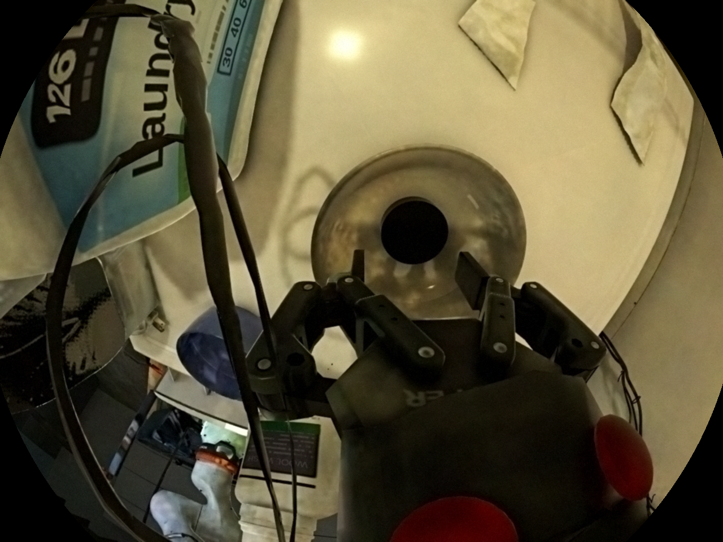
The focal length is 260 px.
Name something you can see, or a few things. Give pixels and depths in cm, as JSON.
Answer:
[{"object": "black disc", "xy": [404, 236], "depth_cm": 18.2}, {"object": "small cream sheet", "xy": [505, 50], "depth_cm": 11.6}]

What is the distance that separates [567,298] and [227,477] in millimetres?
801

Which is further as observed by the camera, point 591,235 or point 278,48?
point 591,235

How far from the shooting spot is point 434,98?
149 millimetres

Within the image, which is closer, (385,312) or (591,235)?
(385,312)

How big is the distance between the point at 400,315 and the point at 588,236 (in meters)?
0.244

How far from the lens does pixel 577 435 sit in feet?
0.088

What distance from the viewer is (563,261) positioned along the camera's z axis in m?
0.207

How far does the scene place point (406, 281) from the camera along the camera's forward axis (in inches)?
8.34

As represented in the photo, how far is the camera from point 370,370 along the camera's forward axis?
0.076 meters

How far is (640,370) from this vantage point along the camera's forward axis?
0.222 metres

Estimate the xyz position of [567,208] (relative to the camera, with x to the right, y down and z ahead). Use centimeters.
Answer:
(18.7, -5.7, 18.1)

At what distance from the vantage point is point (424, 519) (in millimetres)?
24

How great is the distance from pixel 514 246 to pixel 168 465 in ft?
2.908

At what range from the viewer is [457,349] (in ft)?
0.273

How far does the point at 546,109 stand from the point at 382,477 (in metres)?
0.242

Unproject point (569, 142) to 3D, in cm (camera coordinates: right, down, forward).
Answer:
(17.5, -10.9, 15.2)
